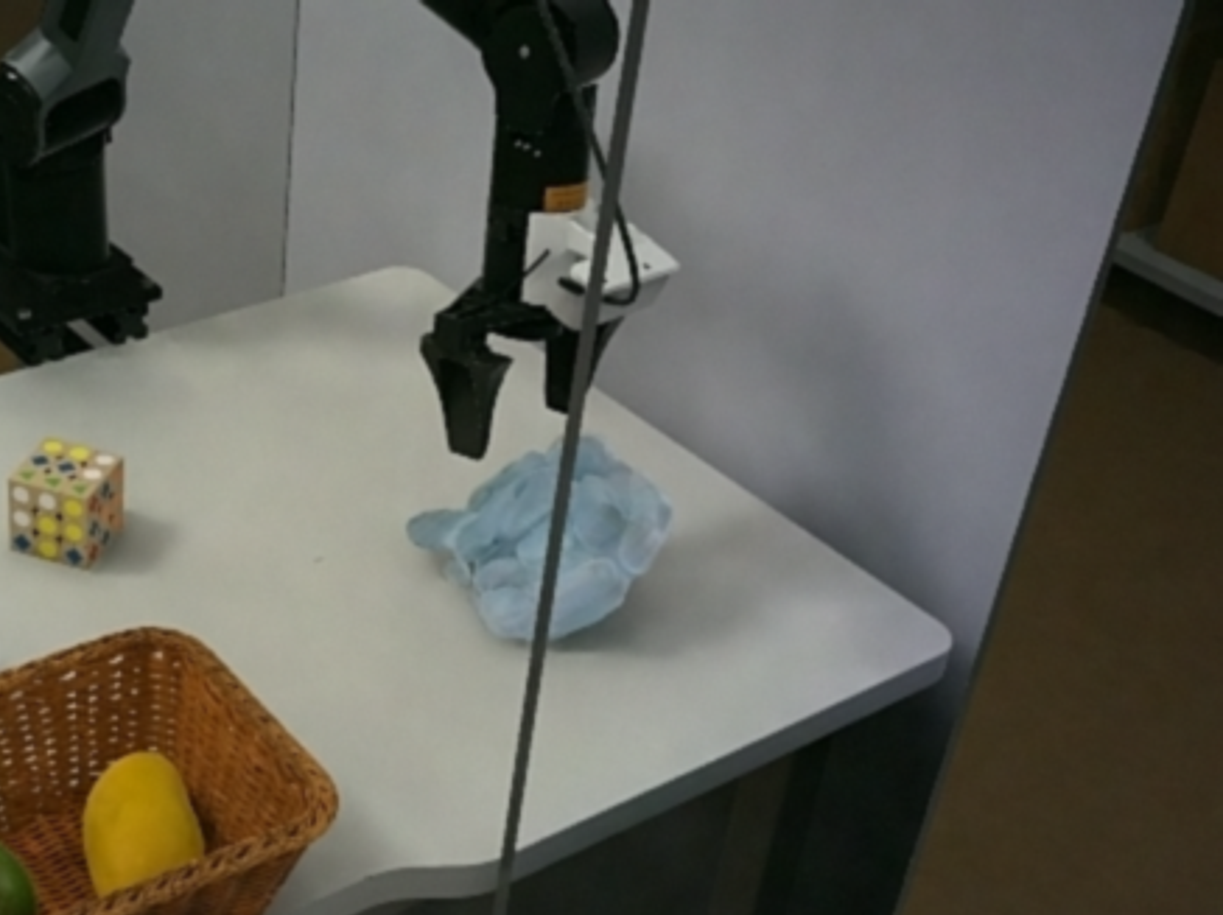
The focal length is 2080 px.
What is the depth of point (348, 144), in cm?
174.2
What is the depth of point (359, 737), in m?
1.23
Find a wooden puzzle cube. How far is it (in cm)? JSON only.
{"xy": [68, 527], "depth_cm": 133.1}
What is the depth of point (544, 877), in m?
1.85
